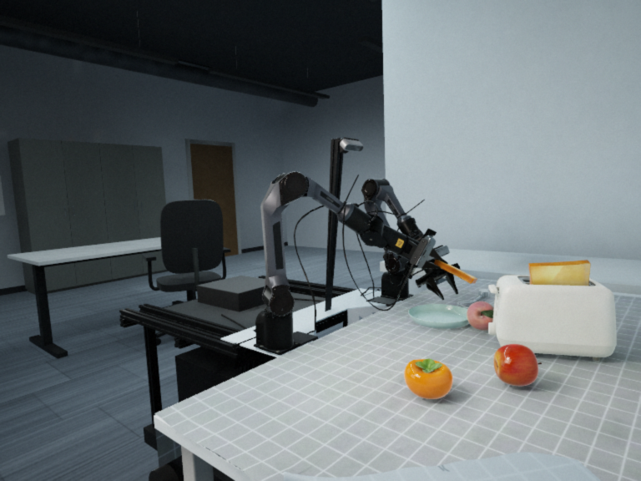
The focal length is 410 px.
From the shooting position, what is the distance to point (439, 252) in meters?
1.277

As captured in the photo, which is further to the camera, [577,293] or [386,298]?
[386,298]

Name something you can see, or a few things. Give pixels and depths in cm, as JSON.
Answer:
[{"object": "light green plate", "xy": [456, 316], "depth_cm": 123.2}, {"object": "toasted bread", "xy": [456, 271], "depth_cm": 111.3}, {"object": "white toaster", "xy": [528, 311], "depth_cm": 90.0}, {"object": "orange persimmon", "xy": [434, 384], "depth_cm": 73.3}, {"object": "red apple", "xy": [512, 369], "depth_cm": 76.7}]

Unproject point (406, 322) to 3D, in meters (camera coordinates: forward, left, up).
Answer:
(1.200, -0.247, -0.238)

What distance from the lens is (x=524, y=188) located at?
6.984ft

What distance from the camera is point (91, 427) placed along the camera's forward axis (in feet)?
6.850

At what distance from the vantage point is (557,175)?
2.026m

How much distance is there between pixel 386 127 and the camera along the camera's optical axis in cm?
259.6

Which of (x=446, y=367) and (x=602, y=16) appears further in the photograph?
(x=602, y=16)

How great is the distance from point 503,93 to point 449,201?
0.622 m

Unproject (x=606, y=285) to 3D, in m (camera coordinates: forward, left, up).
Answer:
(1.470, -1.013, -0.158)

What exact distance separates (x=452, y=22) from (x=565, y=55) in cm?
62.2

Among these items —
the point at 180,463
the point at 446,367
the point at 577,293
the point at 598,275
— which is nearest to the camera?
the point at 446,367

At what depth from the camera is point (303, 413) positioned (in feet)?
2.387

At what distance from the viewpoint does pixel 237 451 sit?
622 mm

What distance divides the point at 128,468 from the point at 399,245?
155.3cm

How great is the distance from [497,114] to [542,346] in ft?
5.290

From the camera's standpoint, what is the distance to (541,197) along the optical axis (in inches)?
82.05
